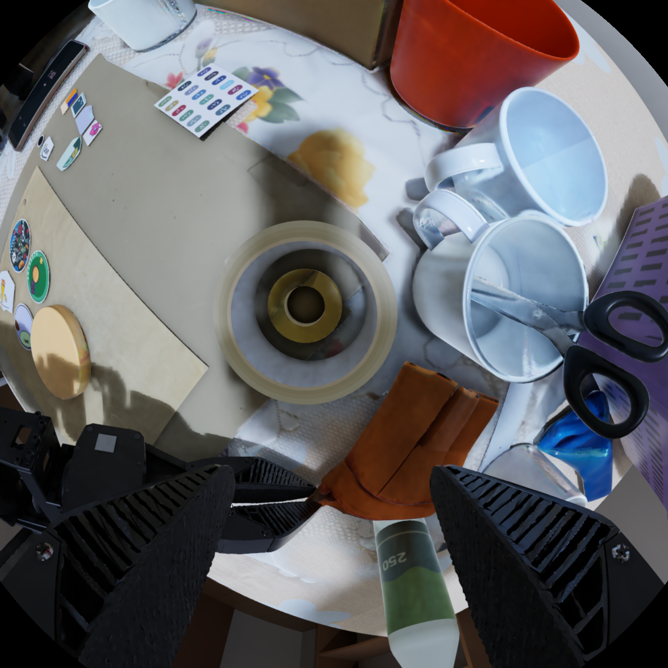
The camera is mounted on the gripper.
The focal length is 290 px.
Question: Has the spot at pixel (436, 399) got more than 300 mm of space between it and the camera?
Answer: No.

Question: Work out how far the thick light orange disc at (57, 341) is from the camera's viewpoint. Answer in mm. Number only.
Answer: 175

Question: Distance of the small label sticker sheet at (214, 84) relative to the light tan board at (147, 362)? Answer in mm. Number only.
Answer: 230

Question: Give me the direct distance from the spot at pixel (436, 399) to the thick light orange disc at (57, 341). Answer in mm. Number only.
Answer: 313

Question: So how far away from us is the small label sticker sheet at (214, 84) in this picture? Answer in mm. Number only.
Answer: 149

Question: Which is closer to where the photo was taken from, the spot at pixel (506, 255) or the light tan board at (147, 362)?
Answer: spot at pixel (506, 255)

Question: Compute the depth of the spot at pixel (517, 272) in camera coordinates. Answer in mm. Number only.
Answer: 163

